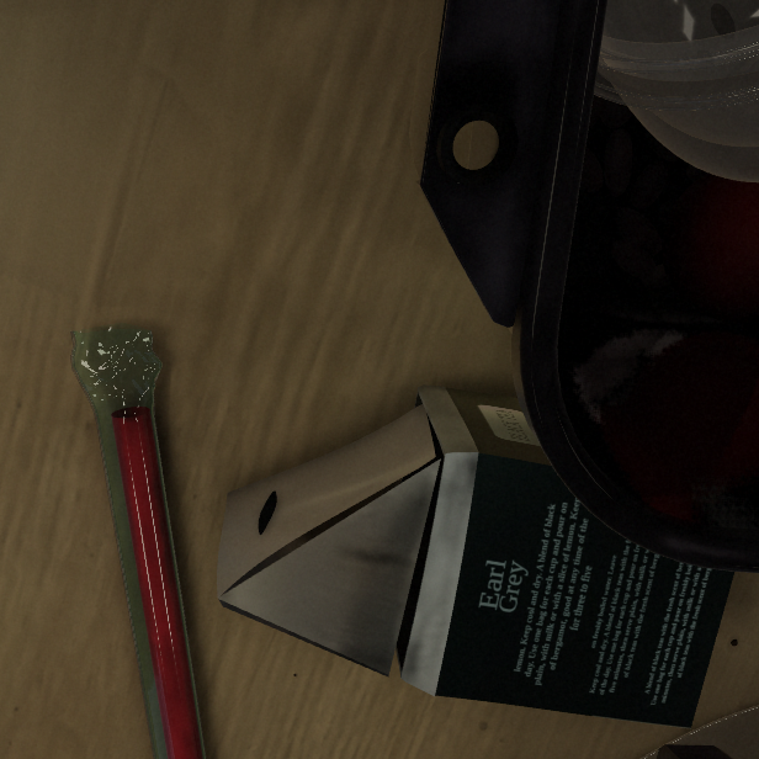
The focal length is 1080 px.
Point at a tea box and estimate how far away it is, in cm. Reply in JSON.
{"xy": [494, 620], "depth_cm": 28.4}
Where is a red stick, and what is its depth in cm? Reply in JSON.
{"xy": [136, 482], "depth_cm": 32.5}
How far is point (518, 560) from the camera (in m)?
0.278
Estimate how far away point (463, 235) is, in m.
0.153
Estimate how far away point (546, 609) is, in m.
0.282
